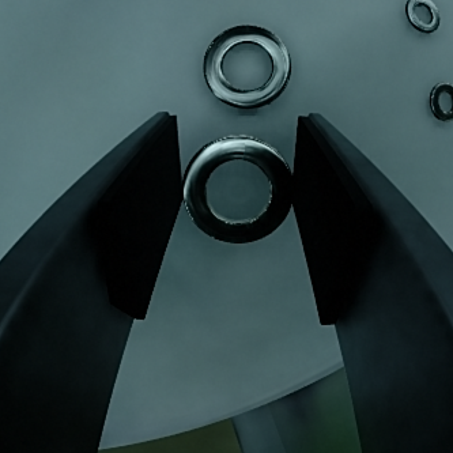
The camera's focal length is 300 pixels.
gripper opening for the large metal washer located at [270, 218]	3.5 cm.
